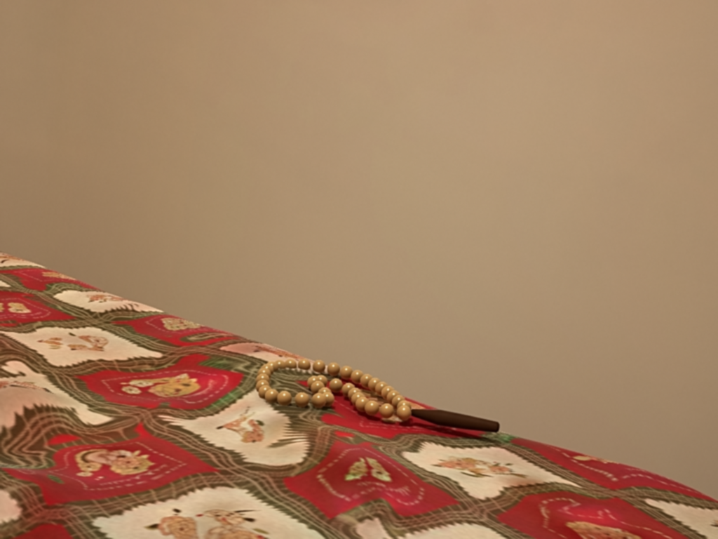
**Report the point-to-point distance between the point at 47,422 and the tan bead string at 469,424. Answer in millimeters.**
223

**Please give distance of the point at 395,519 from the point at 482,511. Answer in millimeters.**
48

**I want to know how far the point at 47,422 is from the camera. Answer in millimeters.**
571

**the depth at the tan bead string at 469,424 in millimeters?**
612

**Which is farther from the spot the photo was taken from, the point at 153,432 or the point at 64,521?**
point at 153,432

